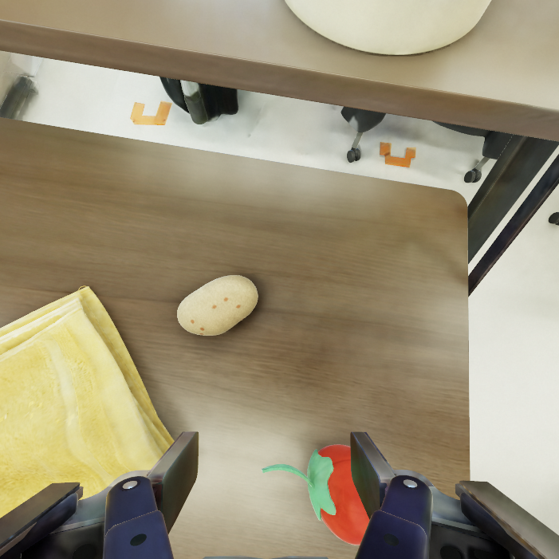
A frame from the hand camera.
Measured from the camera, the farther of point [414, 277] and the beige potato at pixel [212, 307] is point [414, 277].
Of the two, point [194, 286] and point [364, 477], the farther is point [194, 286].
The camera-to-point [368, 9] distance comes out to 11.4 centimeters.
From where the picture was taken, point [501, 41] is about 13.4 centimeters away.
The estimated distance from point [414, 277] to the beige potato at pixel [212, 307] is 18.0 centimeters.
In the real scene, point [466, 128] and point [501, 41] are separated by 98.1 centimeters, point to point.
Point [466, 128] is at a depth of 87.5 centimeters.
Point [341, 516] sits 14.6 centimeters from the camera.
